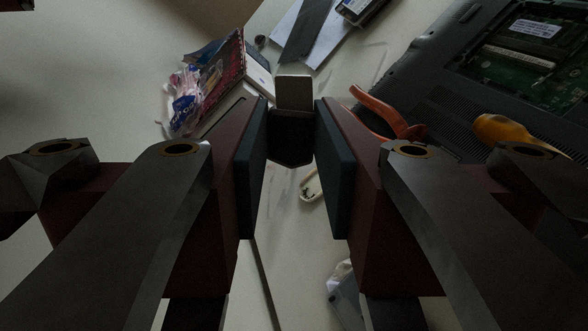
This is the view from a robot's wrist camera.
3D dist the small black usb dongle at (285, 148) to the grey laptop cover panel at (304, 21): 60 cm.
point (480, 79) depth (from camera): 27 cm.
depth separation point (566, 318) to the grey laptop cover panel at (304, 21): 59 cm.
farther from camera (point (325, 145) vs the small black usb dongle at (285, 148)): The small black usb dongle at (285, 148).
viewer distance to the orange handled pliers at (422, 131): 27 cm.
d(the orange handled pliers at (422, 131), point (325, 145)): 23 cm.
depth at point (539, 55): 25 cm.
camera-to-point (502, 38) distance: 28 cm.
